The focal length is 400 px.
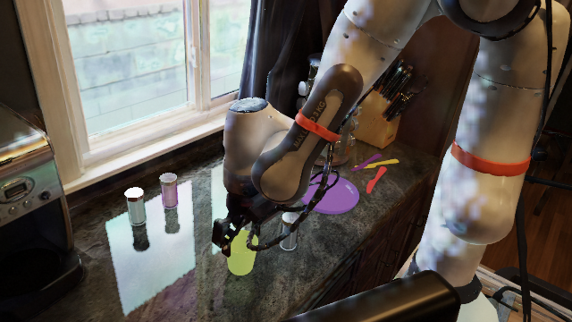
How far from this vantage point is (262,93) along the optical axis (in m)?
1.427

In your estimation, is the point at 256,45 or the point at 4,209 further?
the point at 256,45

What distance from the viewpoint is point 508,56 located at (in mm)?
548

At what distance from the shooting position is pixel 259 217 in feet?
2.422

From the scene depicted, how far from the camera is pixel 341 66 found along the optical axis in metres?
0.582

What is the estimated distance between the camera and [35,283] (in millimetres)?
828

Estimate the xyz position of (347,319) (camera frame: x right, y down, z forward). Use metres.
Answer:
(0.033, 0.086, 0.220)

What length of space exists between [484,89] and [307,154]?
275 millimetres

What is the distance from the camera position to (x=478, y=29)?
19.68 inches

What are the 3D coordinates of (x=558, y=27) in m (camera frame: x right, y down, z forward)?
(0.352, -0.173, 0.523)

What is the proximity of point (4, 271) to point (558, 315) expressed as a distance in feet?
3.884

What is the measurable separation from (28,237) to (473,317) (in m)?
0.963

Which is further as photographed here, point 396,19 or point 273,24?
point 273,24

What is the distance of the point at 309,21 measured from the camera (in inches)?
56.55

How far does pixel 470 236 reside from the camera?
60.8cm

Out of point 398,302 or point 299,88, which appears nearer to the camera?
point 398,302

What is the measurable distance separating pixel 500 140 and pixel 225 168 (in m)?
0.469
